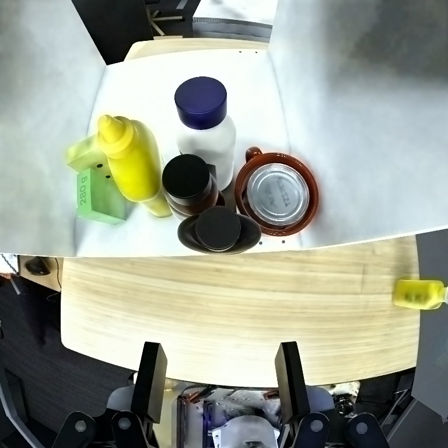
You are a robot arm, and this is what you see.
Left or right: where is the yellow bottle at (405, 296) relative to the jaws?
Should be right.
How far should the end effector advance along its axis to be level with the green box at (98, 200)?
Around 15 cm forward.
Am I to the right of the metal can at (277, 207), meaning I should slide left?
nope
offset fingertips→the spot at pixel (9, 91), gripper frame, all three axes
Roughly 23 cm to the left, 16 cm up and 13 cm forward.
Do you need to move left to be aligned with the green box at (98, 200)?
yep
